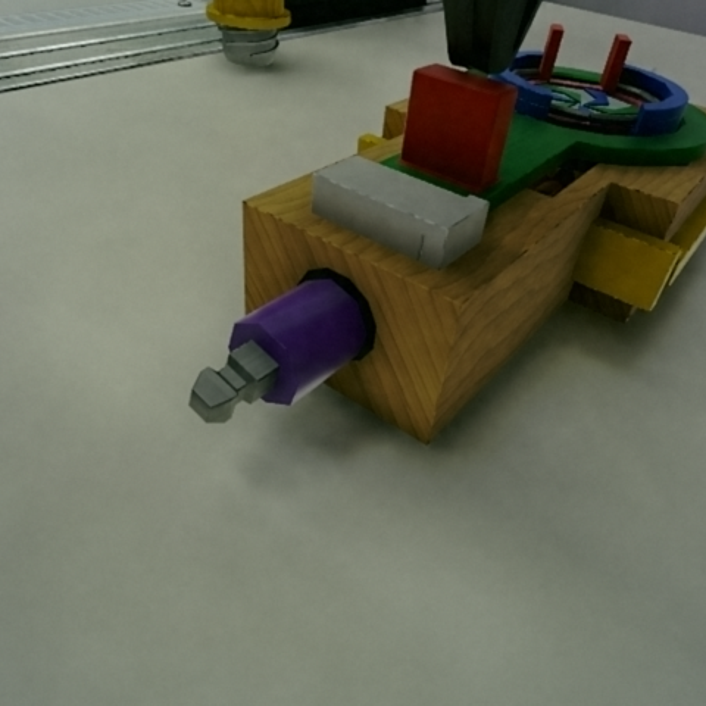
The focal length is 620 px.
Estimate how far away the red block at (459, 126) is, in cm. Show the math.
Physical size ≈ 2.3 cm
Opposite edges: (406, 113), (506, 138)
Size in the image = √((506 − 406)² + (138 − 113)²) = 103 px
Distance from the camera = focal length × physical size ÷ size in the image = 620 × 2.3 ÷ 103 = 13.8 cm
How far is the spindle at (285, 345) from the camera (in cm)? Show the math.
Physical size ≈ 3.9 cm
Opposite edges: (197, 413), (351, 297)
Size in the image = √((351 − 197)² + (413 − 297)²) = 193 px
Distance from the camera = focal length × physical size ÷ size in the image = 620 × 3.9 ÷ 193 = 12.5 cm
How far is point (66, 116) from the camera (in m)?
0.264
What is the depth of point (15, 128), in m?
0.250
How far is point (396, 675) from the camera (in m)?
0.097
